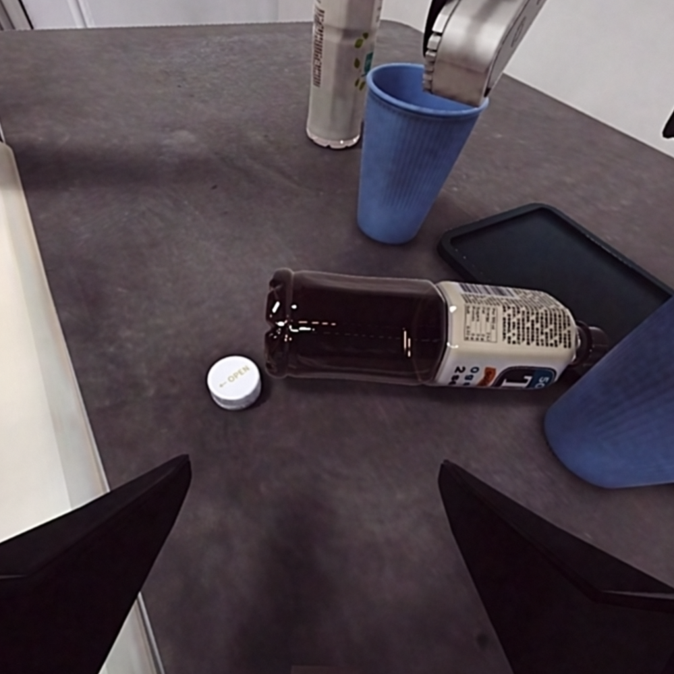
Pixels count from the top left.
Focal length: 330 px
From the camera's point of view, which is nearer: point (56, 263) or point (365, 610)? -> Point (365, 610).
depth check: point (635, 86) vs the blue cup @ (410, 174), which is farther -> Point (635, 86).
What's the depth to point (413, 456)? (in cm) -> 19.4 centimeters.
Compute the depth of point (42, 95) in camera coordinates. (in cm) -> 39.7 centimeters.
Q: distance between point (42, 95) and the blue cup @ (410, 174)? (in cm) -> 45.3 centimeters.
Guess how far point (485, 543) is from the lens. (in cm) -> 8.6 centimeters.
